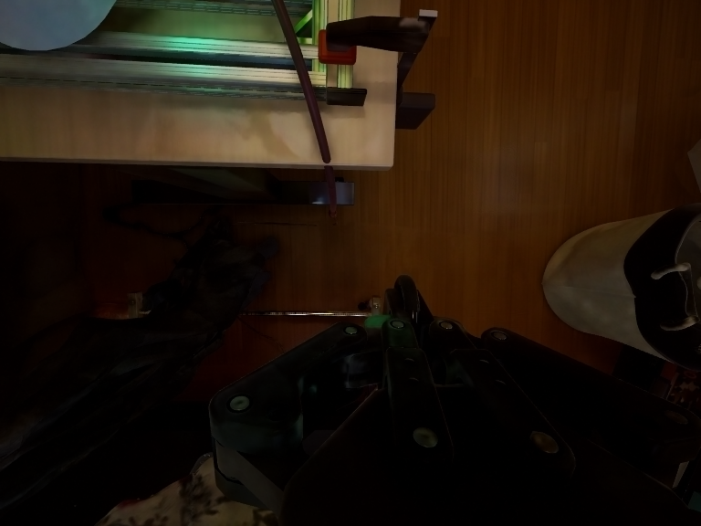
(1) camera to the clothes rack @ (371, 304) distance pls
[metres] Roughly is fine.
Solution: Depth: 1.01 m.
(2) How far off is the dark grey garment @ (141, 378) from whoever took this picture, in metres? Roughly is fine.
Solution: It's roughly 0.55 m from the lens.
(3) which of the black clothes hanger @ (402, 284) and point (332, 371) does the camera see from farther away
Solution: It's the black clothes hanger @ (402, 284).
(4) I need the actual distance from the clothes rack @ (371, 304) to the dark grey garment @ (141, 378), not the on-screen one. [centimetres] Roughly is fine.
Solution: Estimated: 62 cm.
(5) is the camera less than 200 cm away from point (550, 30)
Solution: yes
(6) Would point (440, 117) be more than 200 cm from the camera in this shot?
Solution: no
